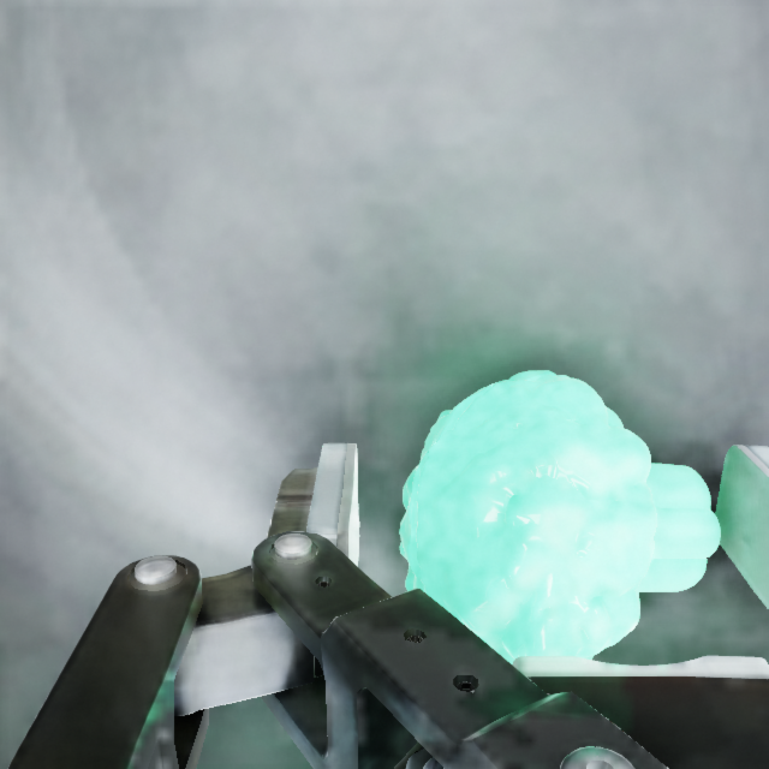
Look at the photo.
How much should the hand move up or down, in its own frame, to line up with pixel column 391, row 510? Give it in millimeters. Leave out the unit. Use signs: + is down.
13
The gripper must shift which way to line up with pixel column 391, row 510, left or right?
left
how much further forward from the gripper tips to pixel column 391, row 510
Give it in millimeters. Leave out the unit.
6
